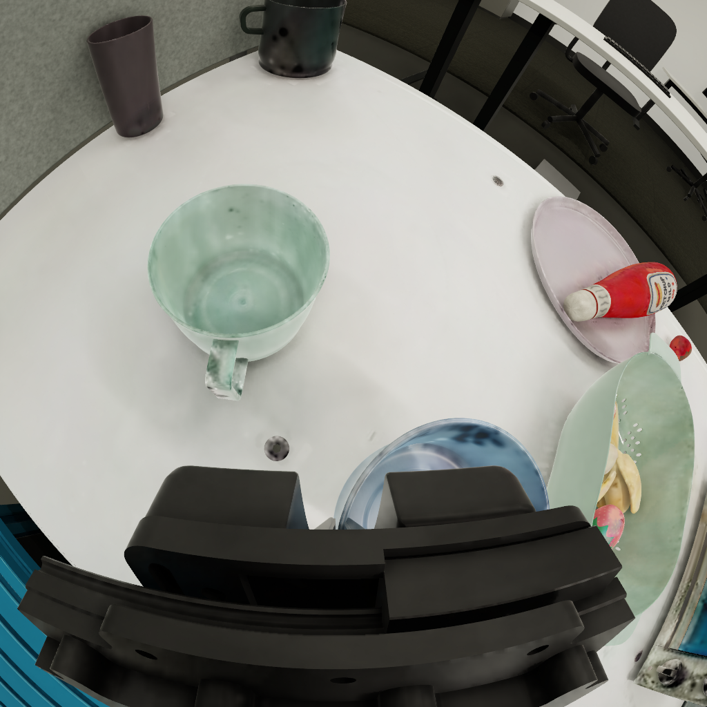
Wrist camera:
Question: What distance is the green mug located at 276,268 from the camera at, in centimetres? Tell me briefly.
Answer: Depth: 32.4 centimetres.

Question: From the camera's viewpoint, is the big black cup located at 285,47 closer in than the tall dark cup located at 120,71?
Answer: no

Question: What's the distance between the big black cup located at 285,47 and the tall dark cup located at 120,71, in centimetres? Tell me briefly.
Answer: The distance is about 24.4 centimetres.

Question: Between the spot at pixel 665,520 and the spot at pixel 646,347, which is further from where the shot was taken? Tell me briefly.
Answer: The spot at pixel 646,347 sits farther back.

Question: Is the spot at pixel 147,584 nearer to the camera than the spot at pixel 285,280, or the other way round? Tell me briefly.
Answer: It's the spot at pixel 147,584.

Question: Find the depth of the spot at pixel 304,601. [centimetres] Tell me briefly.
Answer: I'd estimate 3.9 centimetres.

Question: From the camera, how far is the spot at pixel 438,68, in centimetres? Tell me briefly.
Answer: Close to 115.6 centimetres.

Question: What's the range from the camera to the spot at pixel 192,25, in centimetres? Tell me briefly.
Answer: 31.9 centimetres from the camera.

